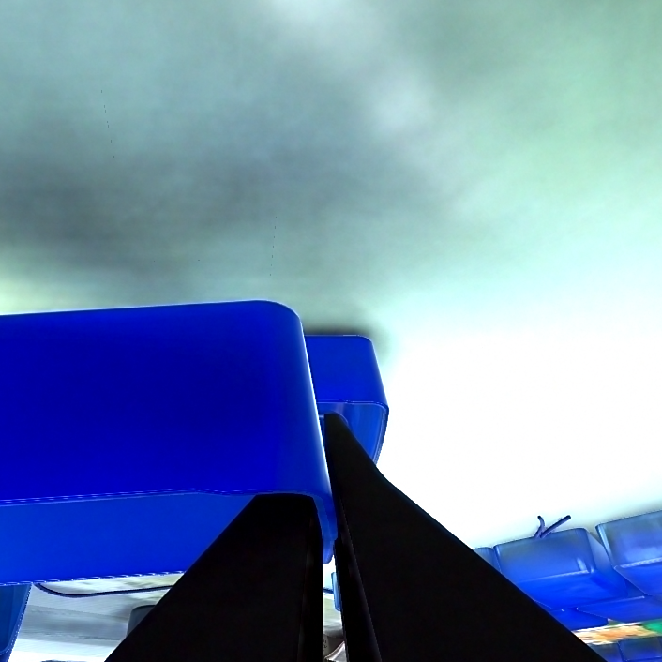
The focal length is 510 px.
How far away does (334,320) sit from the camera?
196 mm

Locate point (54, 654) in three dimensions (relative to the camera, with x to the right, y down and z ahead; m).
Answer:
(-0.475, 0.558, 0.861)

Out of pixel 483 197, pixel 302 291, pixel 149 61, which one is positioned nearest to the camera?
pixel 149 61

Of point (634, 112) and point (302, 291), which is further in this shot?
point (302, 291)

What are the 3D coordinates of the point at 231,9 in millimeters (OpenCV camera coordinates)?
(-22, -71, 112)

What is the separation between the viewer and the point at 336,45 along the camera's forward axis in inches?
4.69

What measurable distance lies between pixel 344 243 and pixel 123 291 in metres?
0.080

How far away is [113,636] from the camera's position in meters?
0.734

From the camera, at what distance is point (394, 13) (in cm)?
11.4

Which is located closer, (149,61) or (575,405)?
(149,61)

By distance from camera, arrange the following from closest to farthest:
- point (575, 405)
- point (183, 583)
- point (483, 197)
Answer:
point (183, 583) < point (483, 197) < point (575, 405)

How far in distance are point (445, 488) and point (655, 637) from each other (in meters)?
0.904

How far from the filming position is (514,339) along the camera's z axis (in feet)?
0.692

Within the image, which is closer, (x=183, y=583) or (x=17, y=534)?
(x=183, y=583)

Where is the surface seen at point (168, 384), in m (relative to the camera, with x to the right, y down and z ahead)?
(-0.024, 0.008, 0.073)

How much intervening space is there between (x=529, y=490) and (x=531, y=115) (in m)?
0.278

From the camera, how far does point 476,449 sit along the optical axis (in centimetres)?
29.1

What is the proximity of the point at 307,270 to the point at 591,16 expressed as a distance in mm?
102

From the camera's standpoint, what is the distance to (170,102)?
0.128m

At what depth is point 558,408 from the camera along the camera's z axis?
257 millimetres

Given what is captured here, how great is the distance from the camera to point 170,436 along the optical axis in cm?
6.8

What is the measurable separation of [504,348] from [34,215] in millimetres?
179

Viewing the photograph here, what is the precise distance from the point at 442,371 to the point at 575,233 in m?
0.084
